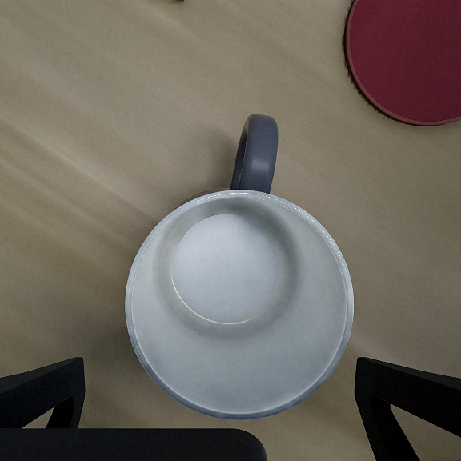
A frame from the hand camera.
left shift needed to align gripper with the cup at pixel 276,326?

no

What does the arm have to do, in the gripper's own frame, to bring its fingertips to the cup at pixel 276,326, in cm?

In gripper coordinates, the offset from the fingertips to the cup at pixel 276,326 is 3 cm to the right, 2 cm down and 8 cm forward.

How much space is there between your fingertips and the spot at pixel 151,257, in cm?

Straight-line range from the fingertips to the spot at pixel 151,257: 8 cm.

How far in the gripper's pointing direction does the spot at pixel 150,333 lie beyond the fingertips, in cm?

The forward distance from the fingertips along the gripper's axis to the spot at pixel 150,333 is 3 cm.

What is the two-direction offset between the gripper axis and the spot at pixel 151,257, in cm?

The sideways and vertical offset from the gripper's axis to the spot at pixel 151,257 is 3 cm to the left and 2 cm up.

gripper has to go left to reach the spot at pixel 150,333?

yes

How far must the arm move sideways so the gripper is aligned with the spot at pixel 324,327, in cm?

In the left-right direction, the spot at pixel 324,327 is displaced from the claw by 4 cm to the right.

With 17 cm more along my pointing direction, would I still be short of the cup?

no

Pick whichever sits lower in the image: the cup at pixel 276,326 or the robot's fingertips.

The robot's fingertips are lower in the image.

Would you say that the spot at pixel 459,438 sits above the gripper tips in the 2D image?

No.

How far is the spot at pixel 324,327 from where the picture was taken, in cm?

The camera is separated from the spot at pixel 324,327 by 19 cm.

